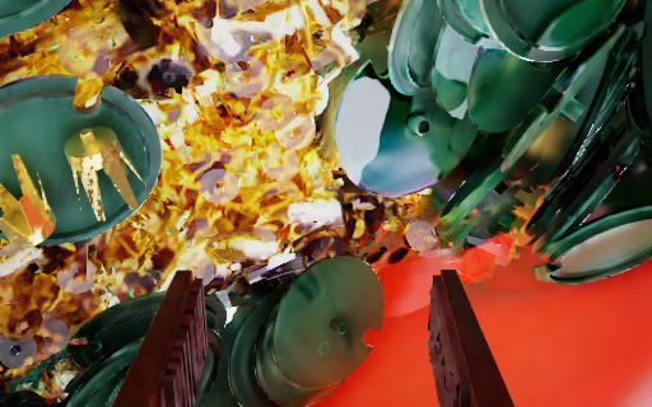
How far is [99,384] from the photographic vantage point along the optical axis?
0.336 m

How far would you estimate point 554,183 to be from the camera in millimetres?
364

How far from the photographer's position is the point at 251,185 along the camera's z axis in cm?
35.9

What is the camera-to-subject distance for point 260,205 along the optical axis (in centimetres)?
35.6

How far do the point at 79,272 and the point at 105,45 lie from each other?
0.413 feet

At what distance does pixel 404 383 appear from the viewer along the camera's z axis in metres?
0.441

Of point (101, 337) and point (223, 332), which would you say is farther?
point (223, 332)

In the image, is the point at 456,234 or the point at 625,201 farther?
the point at 456,234

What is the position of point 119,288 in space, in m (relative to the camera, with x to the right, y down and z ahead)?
(-0.096, 0.039, 0.349)

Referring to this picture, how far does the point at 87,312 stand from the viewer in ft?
1.184

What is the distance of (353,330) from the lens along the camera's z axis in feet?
1.400

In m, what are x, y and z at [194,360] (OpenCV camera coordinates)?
(-0.030, 0.036, 0.173)

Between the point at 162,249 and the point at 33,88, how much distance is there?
11.7cm

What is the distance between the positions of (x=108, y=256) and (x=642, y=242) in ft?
0.845

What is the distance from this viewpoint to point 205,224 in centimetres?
34.5

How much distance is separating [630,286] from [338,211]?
0.164m

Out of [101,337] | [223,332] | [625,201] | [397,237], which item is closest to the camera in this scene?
[101,337]

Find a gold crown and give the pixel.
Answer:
(87, 150)
